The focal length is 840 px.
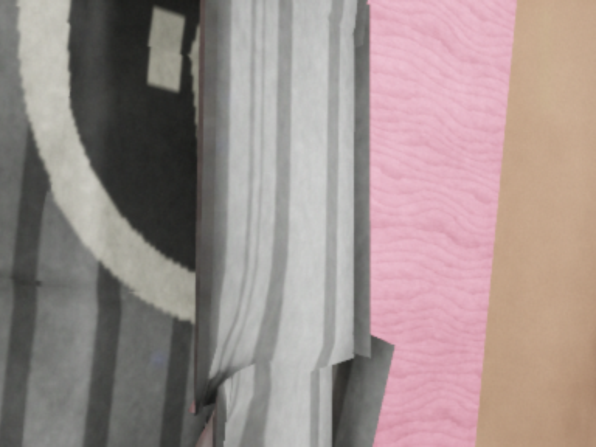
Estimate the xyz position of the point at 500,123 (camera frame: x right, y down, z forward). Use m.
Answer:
(0.094, -0.046, 0.391)

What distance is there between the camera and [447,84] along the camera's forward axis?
363 mm

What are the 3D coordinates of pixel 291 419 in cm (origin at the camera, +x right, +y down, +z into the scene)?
(-0.2, 4.5, 19.2)

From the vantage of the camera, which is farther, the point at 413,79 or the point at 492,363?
the point at 492,363

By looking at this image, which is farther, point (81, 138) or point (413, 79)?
point (413, 79)

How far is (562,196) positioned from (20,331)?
456mm

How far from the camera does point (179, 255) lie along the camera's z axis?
0.838ft

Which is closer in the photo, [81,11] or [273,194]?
[273,194]

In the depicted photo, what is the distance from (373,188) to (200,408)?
7.34 inches

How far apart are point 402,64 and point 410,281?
0.292 ft

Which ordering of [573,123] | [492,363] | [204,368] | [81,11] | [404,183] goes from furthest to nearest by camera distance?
[573,123], [492,363], [404,183], [81,11], [204,368]

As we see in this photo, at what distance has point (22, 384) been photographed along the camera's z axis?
219mm

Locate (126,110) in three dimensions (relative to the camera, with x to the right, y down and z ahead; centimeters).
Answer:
(-5.0, -3.3, 24.3)

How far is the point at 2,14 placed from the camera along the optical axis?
0.217m

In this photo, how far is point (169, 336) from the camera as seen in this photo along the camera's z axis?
251mm

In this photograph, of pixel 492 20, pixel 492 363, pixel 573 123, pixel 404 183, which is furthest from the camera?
pixel 573 123

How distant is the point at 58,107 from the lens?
0.228 meters

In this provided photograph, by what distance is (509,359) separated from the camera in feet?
1.830

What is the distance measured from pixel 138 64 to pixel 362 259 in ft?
0.293

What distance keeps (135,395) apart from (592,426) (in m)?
0.487

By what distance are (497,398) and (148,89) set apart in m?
0.380

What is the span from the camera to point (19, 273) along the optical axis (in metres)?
0.221

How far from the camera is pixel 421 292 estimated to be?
35.5 cm
